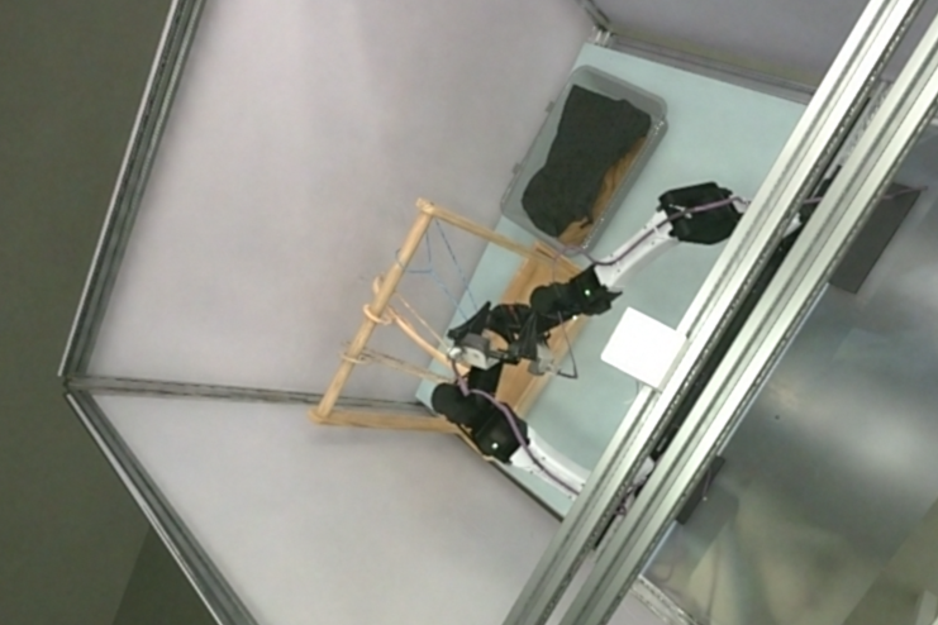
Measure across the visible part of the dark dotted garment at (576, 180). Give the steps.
Actual span ≈ 35.9 cm
Edges: (551, 236), (614, 100)
Span in pixels = √((614 − 551)² + (236 − 100)²) = 150 px
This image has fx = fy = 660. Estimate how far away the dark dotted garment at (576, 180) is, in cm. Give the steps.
Depth = focal length × actual span / span in pixels = 660 × 35.9 / 150 = 158.0 cm
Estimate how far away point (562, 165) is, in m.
1.690
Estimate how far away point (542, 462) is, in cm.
112.7
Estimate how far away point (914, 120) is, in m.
0.459
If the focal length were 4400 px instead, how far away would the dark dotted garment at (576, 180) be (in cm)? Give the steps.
Depth = focal length × actual span / span in pixels = 4400 × 35.9 / 150 = 1053.1 cm
